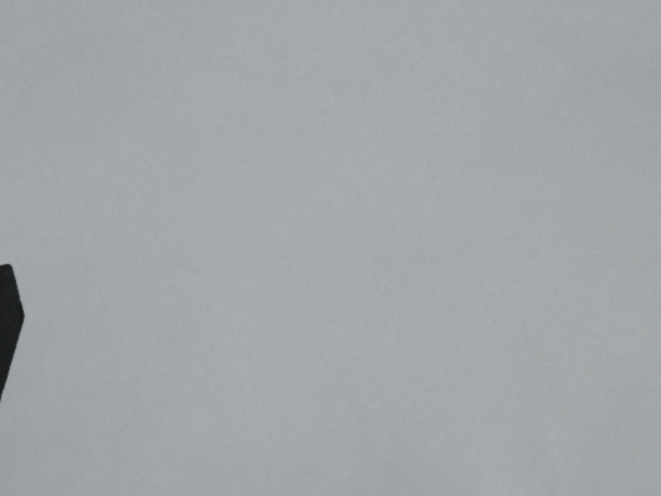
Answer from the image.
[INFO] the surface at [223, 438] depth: 22.6 cm
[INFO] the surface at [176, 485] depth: 21.9 cm
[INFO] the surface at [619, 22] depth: 32.0 cm
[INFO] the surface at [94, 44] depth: 34.3 cm
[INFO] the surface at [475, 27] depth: 32.6 cm
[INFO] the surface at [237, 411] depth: 23.1 cm
